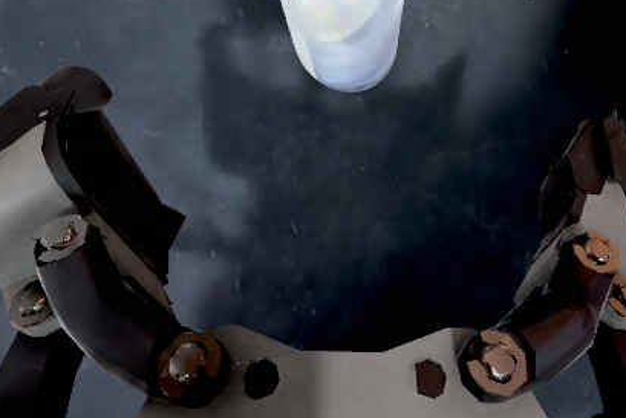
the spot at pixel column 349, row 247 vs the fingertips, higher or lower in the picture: Lower
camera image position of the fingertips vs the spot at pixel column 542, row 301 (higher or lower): Higher
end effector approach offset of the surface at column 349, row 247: 0.009 m
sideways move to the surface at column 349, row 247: Left 0.004 m
